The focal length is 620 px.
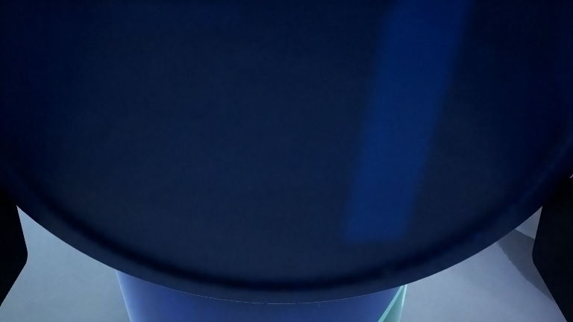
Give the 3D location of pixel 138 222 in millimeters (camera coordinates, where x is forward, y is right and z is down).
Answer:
(86, -20, 9)

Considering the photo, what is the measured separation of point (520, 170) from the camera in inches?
3.14

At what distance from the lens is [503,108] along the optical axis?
7.3 cm

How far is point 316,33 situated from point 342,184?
23 mm

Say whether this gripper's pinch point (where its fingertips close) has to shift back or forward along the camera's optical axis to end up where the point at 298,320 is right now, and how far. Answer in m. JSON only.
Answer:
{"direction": "forward", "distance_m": 0.033}

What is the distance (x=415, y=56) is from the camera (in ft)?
0.225

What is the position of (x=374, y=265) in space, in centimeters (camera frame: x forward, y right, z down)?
(9.2, 1.3, 1.6)

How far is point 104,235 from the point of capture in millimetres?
88

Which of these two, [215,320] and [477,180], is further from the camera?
[215,320]

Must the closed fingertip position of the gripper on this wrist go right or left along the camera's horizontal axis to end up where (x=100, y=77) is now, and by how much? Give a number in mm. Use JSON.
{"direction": "left", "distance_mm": 20}

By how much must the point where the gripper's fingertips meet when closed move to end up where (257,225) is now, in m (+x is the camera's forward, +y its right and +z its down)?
(0.000, -0.003, 0.001)

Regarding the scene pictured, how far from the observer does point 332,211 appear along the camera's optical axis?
8.5 cm

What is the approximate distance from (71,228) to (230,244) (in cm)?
2.2

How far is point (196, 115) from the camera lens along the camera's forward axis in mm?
74

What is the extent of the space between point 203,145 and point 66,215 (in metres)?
0.023

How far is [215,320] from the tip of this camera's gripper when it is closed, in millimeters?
42

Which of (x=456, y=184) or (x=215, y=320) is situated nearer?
(x=456, y=184)

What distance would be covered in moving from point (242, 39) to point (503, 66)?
2.9 cm

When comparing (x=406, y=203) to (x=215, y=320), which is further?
(x=215, y=320)

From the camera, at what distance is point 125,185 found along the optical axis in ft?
0.268

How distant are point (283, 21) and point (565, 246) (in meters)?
0.045

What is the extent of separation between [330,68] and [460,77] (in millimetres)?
15

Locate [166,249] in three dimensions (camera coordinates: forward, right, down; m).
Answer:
(0.090, -0.017, 0.013)

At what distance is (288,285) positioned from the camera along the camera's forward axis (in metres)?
0.095

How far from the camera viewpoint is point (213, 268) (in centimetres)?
9.3
